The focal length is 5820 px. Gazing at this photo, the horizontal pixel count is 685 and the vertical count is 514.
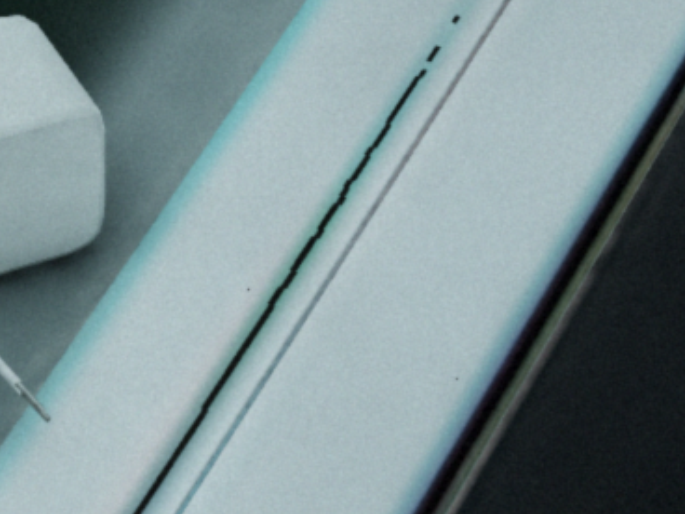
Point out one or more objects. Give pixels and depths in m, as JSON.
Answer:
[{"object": "white box", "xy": [0, 125], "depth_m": 0.604}]

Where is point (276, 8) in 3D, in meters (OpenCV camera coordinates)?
(-0.007, -0.028, 0.655)

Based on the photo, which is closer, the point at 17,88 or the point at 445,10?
the point at 17,88

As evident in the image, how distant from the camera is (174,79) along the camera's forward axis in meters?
0.645

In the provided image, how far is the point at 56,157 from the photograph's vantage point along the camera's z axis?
1.998ft

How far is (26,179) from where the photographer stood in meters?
0.609

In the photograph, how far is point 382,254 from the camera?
2.030ft

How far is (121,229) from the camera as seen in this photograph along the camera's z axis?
0.625 m

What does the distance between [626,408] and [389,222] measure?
0.036m

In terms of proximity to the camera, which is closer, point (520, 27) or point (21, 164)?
point (21, 164)

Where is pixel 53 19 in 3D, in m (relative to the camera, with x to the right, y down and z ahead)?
(-0.032, -0.027, 0.652)

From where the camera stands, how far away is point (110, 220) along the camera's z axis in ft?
2.053

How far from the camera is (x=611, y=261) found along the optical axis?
0.623m

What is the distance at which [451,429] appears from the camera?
1.962 ft

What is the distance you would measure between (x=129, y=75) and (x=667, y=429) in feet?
0.264

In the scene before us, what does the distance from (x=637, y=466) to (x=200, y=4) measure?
0.088m

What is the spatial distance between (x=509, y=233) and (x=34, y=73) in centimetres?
5.4
